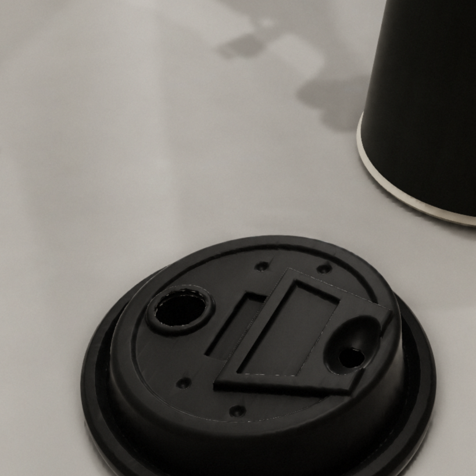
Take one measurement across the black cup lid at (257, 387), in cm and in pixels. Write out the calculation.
Actual size ≈ 8.8 cm
Opposite edges: (106, 463), (411, 310)
Size in pixels = √((411 - 106)² + (463 - 310)²) = 341 px
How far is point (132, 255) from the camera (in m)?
0.298
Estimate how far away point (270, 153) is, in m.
0.326
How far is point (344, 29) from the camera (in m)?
0.373
